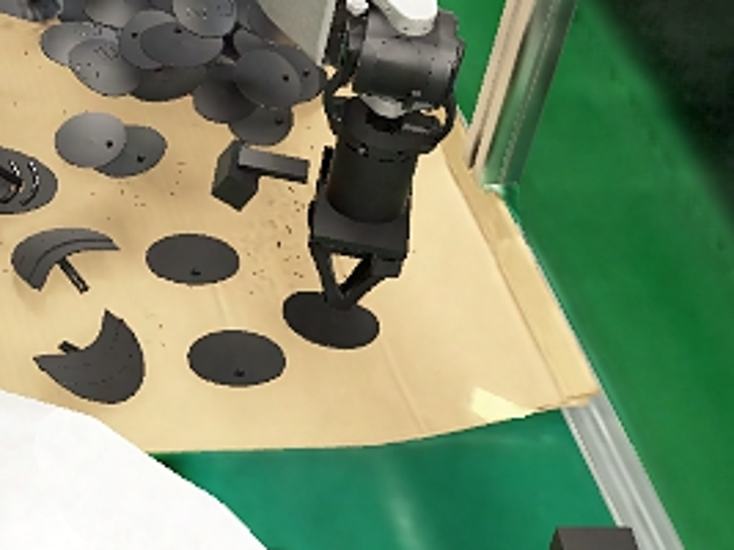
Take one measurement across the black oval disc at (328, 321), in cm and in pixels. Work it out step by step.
Actual span ≈ 7.0 cm
Opposite edges: (283, 305), (374, 338)
Apparent span = √((374 - 283)² + (338 - 305)²) = 97 px
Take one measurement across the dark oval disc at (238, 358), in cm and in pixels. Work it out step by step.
Actual span ≈ 7.2 cm
Opposite edges: (186, 358), (285, 358)
Apparent span = 285 - 186 = 99 px
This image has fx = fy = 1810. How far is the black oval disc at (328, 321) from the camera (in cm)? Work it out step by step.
Distance from the camera = focal length · actual span / apparent span = 1810 · 7.0 / 97 = 130.6 cm
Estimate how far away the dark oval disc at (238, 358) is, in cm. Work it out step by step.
Distance from the camera = focal length · actual span / apparent span = 1810 · 7.2 / 99 = 131.6 cm
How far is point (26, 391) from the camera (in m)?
1.258
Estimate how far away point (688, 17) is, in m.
1.760
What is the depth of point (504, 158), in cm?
145.1
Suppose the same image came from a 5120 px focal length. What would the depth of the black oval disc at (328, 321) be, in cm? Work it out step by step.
Distance from the camera = focal length · actual span / apparent span = 5120 · 7.0 / 97 = 369.5 cm
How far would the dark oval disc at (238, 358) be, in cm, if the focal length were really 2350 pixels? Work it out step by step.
Distance from the camera = focal length · actual span / apparent span = 2350 · 7.2 / 99 = 170.9 cm
